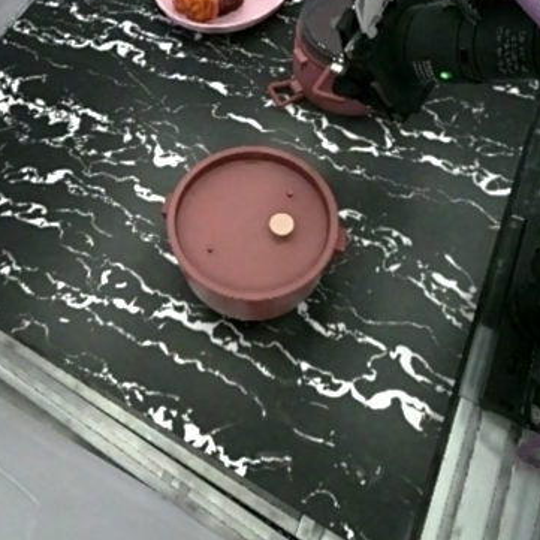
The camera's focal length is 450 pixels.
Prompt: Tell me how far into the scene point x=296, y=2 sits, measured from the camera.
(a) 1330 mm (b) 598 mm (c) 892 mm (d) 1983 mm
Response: b

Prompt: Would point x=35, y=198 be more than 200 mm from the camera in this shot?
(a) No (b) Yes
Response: b

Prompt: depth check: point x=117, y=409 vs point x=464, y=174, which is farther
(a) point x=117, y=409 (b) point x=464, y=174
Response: b

